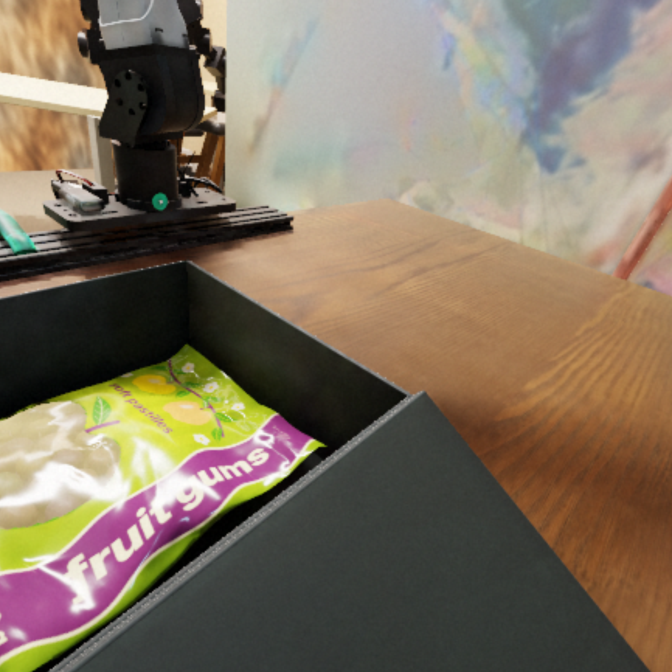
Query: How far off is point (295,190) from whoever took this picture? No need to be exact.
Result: 1.35m
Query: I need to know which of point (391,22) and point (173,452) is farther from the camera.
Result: point (391,22)
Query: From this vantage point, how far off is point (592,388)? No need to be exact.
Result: 0.38m
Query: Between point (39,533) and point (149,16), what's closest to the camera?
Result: point (39,533)
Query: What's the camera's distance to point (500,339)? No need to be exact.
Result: 0.43m
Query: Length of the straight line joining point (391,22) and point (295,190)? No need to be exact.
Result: 0.49m
